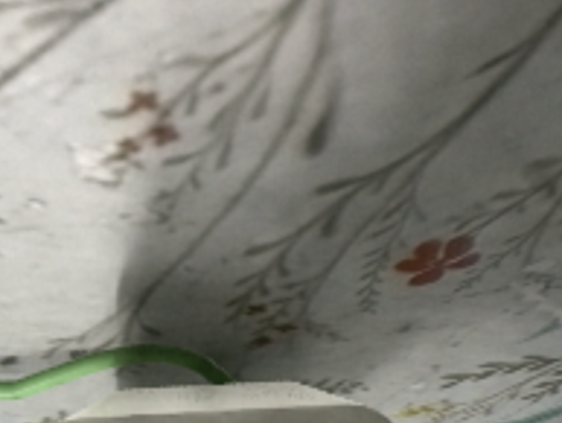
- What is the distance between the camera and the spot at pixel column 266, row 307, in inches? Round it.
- That's 5 in.
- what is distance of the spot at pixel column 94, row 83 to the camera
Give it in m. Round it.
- Estimated at 0.07 m.
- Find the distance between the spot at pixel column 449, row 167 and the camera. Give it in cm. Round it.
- The spot at pixel column 449, row 167 sits about 9 cm away.
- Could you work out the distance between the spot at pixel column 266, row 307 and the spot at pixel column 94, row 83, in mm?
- Somewhere around 60 mm.
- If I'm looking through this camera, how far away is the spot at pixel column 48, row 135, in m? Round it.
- The depth is 0.08 m.
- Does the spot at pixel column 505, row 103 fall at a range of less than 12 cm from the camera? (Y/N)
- Y
